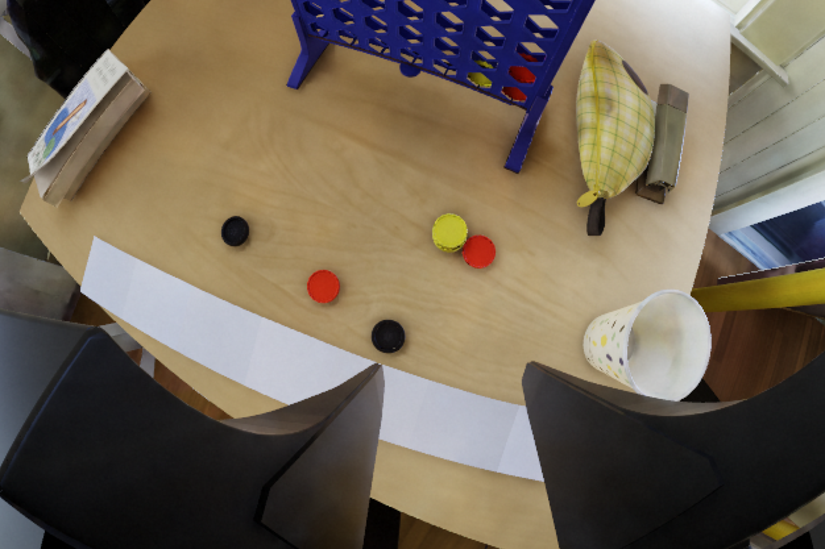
Input: What distance is the point at x=620, y=92 from the robot's fingertips?
Output: 36.7 cm
Input: Give the along-axis distance from the fingertip plane to the stapler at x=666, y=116.
Output: 28.8 cm
Input: How far from the tips of my gripper is the white paper strip at pixel x=276, y=362?
Output: 27.8 cm
Input: Tell me if the white patterned paper cup at pixel x=667, y=344 is further right than the fingers. Write 1 for yes and 0 for no.
Output: 1
